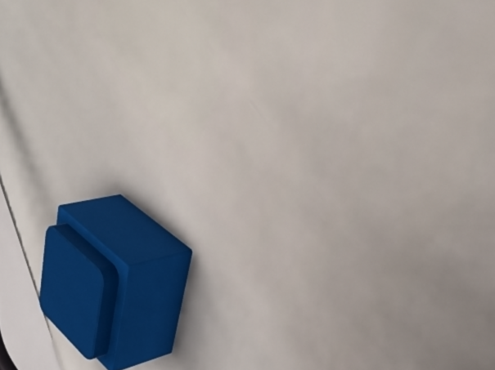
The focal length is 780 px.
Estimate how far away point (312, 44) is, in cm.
14.7
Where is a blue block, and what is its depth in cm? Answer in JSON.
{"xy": [93, 256], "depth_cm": 18.3}
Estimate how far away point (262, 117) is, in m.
0.16
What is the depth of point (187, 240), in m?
0.19
